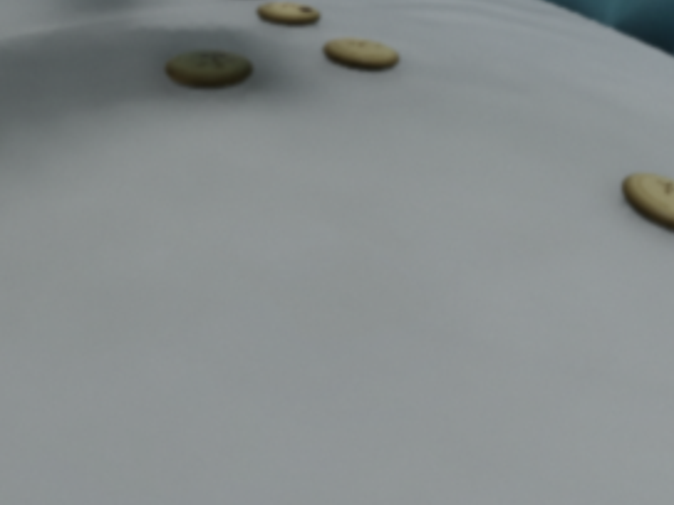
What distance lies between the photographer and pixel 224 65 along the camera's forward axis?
0.150m

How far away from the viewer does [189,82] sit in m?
0.145

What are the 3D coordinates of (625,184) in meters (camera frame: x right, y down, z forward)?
(0.067, -0.016, 0.124)

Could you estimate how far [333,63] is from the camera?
17.6 centimetres

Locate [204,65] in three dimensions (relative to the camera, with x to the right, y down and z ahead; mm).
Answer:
(-37, -48, 149)

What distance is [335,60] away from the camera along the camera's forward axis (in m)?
0.173

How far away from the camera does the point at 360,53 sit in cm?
17.3

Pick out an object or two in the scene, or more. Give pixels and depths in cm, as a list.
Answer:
- beige disc (335, 50): 17.4 cm

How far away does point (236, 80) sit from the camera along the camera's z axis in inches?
5.87

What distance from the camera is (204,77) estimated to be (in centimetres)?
14.5

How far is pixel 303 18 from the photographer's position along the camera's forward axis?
0.205 meters
